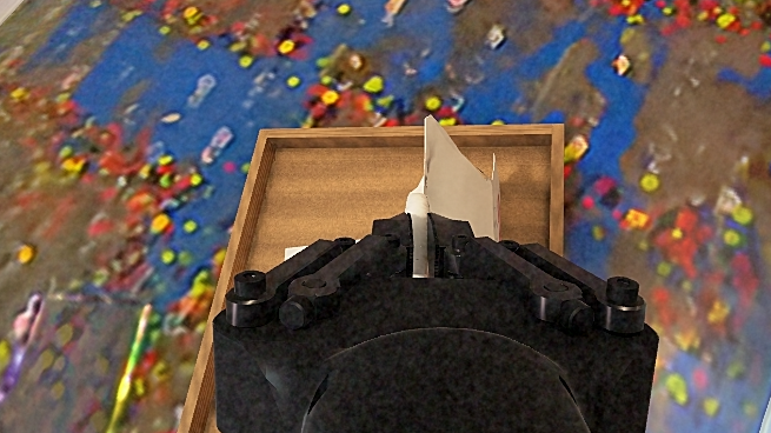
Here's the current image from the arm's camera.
Q1. how far left-right is the wooden tray wall located at (556, 226) relative to the hand
Reply in plain English.
A1. Laterally, the wooden tray wall located at (556, 226) lies away from the gripper tips by 90 mm right.

Q2. I need the approach-axis distance from the fingertips to the wooden tray wall located at (556, 226). Reply in plain English.
A2. Moving straight along its axis, the tool tip reaches the level of the wooden tray wall located at (556, 226) after 116 mm.

Q3. Tell me whether the wooden tray wall located at (556, 226) is above or below the gripper axis in the wrist view, and how far. Reply in plain English.
A3. In the end effector frame, the vertical misalignment between the approach axis and the wooden tray wall located at (556, 226) is 42 mm down.

